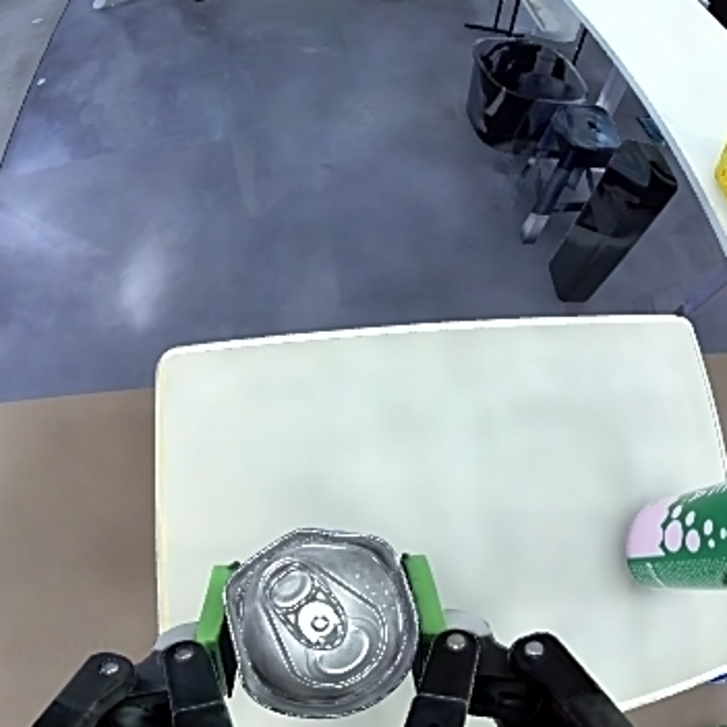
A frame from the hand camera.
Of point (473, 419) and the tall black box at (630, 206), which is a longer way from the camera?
tall black box at (630, 206)
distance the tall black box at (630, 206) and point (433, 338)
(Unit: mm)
1106
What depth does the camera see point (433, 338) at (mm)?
304
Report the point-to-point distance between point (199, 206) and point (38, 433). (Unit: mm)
1372
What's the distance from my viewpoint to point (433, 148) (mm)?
1831
